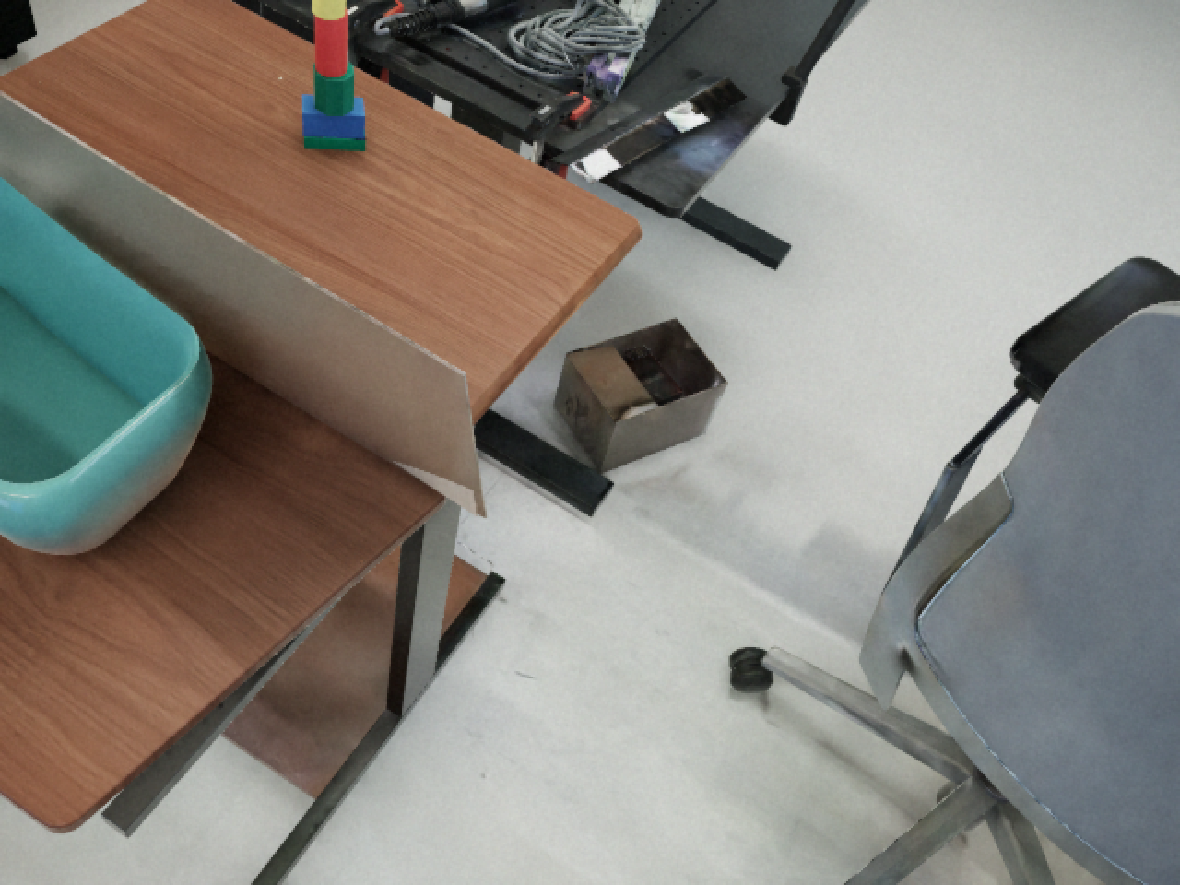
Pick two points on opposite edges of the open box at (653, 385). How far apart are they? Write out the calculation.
Real size ~ 27.9 cm
Endpoints: (562, 421), (713, 363)
Size in the image = sqrt((713 - 562)**2 + (421 - 363)**2) = 162 px
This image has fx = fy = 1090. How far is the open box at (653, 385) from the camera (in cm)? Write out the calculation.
Distance = focal length * real size / size in the image = 1090 * 27.9 / 162 = 187.7 cm
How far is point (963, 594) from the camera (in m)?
1.04
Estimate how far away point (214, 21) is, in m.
1.19
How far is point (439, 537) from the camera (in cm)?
117.7
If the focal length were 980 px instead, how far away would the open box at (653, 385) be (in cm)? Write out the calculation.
Distance = focal length * real size / size in the image = 980 * 27.9 / 162 = 168.8 cm
